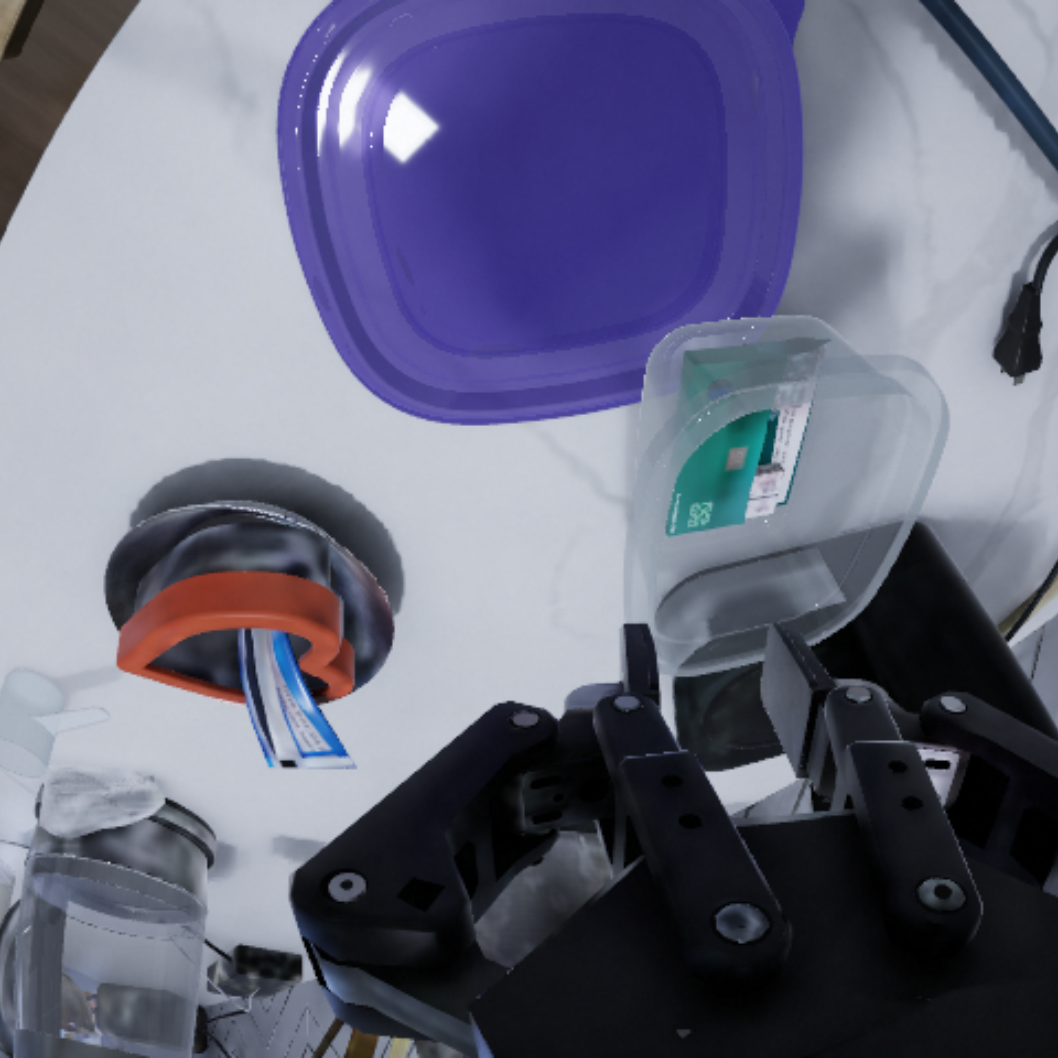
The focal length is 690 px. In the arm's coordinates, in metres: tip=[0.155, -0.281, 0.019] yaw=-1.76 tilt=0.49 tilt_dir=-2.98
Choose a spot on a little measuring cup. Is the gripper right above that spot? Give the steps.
Little measuring cup: at (40, 704)
Where the gripper would land: (654, 516)
Offset right in the picture ≈ -0.329 m
Offset up in the picture ≈ -0.142 m
Picture right, in the arm's axes = (cos(yaw), sin(yaw)) = (cos(-1.76), sin(-1.76)) = (-0.188, -0.982)
Picture up, in the arm's axes = (-sin(yaw), cos(yaw)) = (0.982, -0.188)
Move = offset right * picture right + offset up * picture up = -0.329 * (-0.188, -0.982) + (-0.142) * (0.982, -0.188) = (-0.078, 0.350) m
Goal = tip + move = (0.155, -0.281) + (-0.078, 0.350) = (0.077, 0.069) m
Distance to move = sqrt((-0.078)^2 + 0.350^2) = 0.359 m
Lined up (within 0.02 m)? 0.359 >= 0.02, so no
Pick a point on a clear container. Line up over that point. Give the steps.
Clear container: at (704, 624)
Where the gripper would land: (654, 516)
Offset right in the picture ≈ 0.037 m
Offset up in the picture ≈ -0.094 m
Picture right, in the arm's axes = (cos(yaw), sin(yaw)) = (cos(-1.76), sin(-1.76)) = (-0.188, -0.982)
Picture up, in the arm's axes = (-sin(yaw), cos(yaw)) = (0.982, -0.188)
Move = offset right * picture right + offset up * picture up = 0.037 * (-0.188, -0.982) + (-0.094) * (0.982, -0.188) = (-0.099, -0.019) m
Goal = tip + move = (0.155, -0.281) + (-0.099, -0.019) = (0.056, -0.300) m
Distance to move = sqrt((-0.099)^2 + (-0.019)^2) = 0.101 m
Lined up before moving (within 0.02 m)? 0.101 >= 0.02, so no
